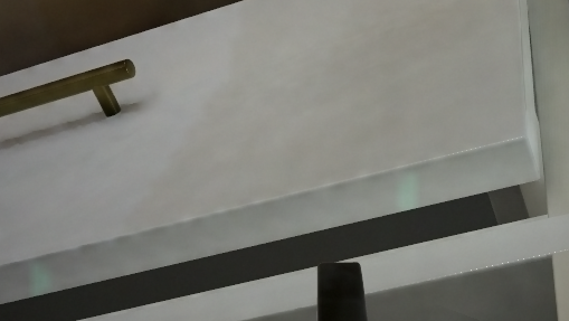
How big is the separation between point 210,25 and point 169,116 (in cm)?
12.3

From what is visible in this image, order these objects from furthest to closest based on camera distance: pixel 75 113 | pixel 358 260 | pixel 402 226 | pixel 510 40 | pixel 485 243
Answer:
pixel 402 226, pixel 75 113, pixel 510 40, pixel 358 260, pixel 485 243

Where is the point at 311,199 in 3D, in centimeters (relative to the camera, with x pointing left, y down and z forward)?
(-0.9, 1.4, 33.8)

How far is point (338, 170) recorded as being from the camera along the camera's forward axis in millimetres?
340

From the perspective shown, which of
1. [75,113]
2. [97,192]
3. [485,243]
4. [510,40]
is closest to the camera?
[485,243]

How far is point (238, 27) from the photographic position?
0.537 metres

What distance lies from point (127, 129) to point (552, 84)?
19.8 centimetres

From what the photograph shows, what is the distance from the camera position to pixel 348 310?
5.60 inches

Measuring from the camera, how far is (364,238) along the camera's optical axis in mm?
632

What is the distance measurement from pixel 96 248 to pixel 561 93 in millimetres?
191

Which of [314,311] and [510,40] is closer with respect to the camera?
[314,311]

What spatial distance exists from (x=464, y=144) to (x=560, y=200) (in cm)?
3.7

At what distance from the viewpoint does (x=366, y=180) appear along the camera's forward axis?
330 mm

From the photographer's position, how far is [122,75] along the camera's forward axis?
0.473 metres

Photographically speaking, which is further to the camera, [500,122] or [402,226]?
[402,226]

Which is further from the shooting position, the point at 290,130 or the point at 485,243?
the point at 290,130

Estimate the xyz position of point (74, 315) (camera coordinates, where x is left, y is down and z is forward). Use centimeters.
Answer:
(15.3, 11.4, 71.4)

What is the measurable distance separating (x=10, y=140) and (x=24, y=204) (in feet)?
0.317

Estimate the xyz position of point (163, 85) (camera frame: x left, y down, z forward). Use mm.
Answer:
(62, -38, 498)

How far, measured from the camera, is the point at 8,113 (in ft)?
1.635

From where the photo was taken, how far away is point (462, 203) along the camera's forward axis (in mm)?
604

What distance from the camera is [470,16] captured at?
1.379ft

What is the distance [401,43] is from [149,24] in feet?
1.097
